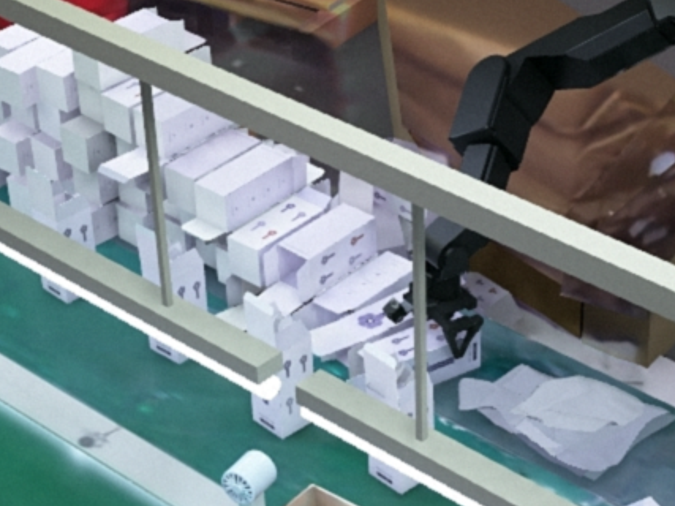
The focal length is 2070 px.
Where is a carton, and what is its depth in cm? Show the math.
Pixel: (222, 192)
Opposite edges: (197, 215), (298, 155)
Apparent size = √((298 − 197)² + (215 − 155)²) = 117 px
Physical size ≈ 20.0 cm
Distance from the camera = focal length × physical size ÷ apparent size = 2070 × 20.0 ÷ 117 = 353.8 cm
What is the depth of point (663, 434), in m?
3.151
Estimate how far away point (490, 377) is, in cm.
328.8
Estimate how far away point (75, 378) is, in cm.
333.5
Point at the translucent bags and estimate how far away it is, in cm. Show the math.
Pixel: (607, 400)
Opposite edges: (529, 396), (641, 410)
Apparent size = √((641 − 529)² + (410 − 396)²) = 113 px
Physical size ≈ 17.7 cm
Distance from the camera = focal length × physical size ÷ apparent size = 2070 × 17.7 ÷ 113 = 324.2 cm
